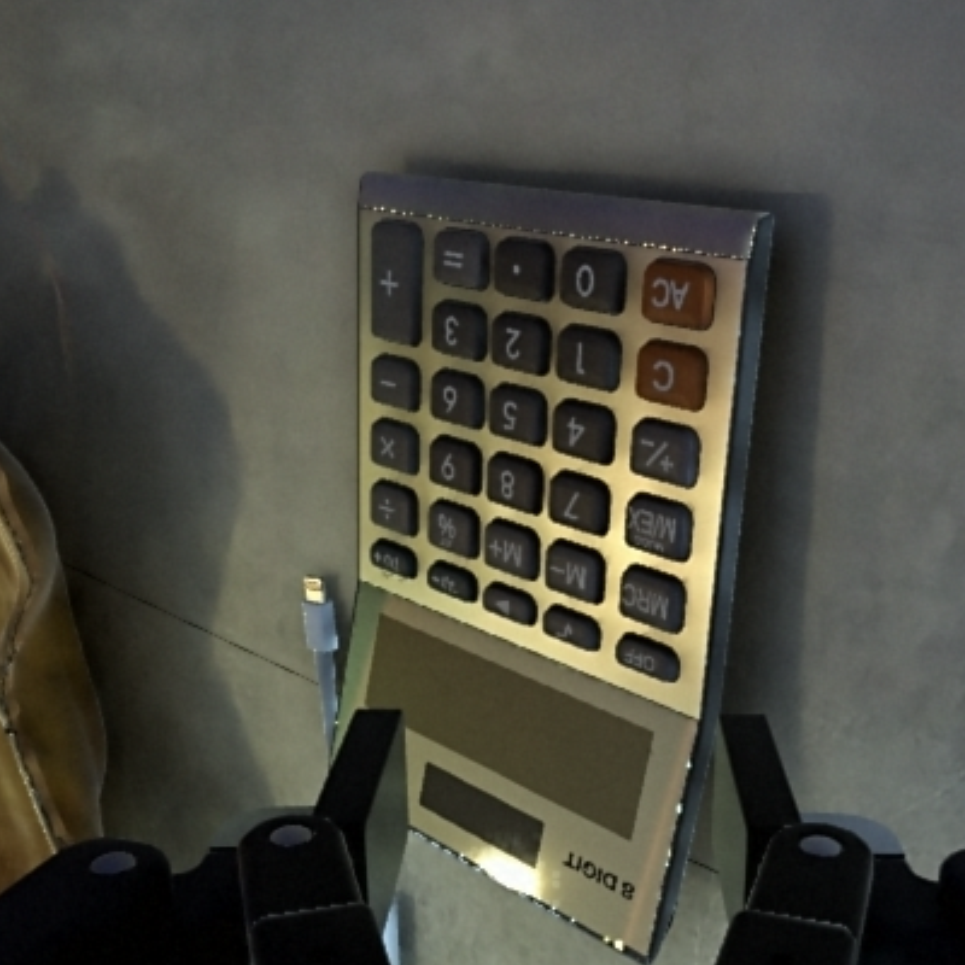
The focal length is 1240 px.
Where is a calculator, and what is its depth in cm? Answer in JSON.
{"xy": [527, 592], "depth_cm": 25.3}
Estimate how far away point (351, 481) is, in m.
0.306
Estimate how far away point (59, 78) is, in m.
0.346
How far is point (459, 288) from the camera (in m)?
0.247
